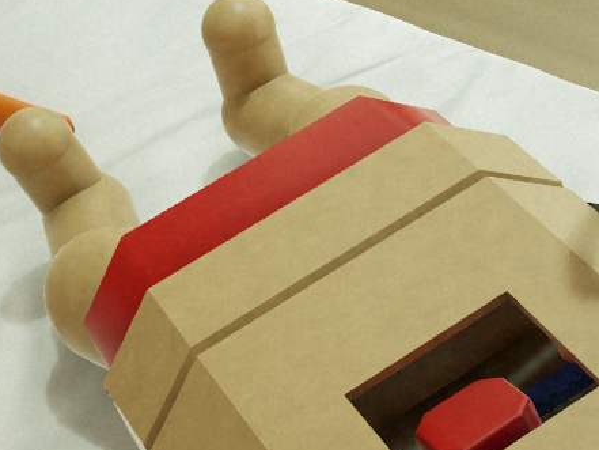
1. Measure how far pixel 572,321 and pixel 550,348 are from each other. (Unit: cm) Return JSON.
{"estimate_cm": 7.8}
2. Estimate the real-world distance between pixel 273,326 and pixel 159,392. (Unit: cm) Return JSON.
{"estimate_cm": 3.6}
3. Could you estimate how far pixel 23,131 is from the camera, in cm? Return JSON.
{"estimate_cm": 57.6}
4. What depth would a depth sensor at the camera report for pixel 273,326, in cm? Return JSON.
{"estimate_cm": 43.5}
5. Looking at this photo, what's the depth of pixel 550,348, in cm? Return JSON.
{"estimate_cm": 48.3}
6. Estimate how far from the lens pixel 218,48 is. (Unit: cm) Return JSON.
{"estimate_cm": 59.4}
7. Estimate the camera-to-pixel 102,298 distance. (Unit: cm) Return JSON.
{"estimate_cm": 49.4}
